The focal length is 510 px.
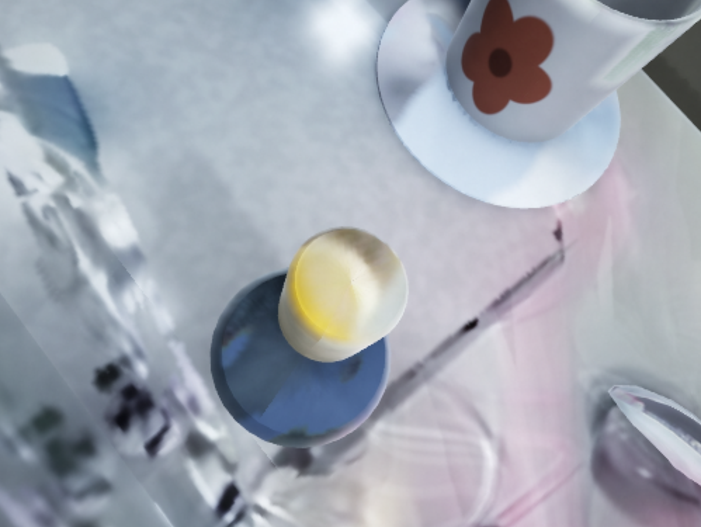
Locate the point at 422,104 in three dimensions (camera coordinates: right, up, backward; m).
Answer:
(0.039, 0.087, -0.283)

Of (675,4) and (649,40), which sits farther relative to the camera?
(675,4)

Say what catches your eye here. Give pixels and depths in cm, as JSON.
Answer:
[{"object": "dark blue bottle", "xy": [269, 381], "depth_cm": 13.5}]

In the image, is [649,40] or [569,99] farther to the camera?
[569,99]

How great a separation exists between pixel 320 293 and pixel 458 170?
0.187m

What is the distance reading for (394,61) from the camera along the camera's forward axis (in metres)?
0.288

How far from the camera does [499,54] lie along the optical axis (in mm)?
241

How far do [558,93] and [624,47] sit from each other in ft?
0.117

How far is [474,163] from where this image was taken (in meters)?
0.279

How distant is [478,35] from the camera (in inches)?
9.81

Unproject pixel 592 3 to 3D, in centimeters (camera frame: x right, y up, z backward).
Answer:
(9.2, 9.9, -19.6)

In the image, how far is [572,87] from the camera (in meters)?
0.236

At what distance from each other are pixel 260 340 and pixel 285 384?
0.044ft

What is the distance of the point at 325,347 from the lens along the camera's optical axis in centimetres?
11.5

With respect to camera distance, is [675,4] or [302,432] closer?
[302,432]

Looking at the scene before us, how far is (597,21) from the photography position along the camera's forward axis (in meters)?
0.200

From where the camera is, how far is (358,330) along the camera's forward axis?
0.353 ft

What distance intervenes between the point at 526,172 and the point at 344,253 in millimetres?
204
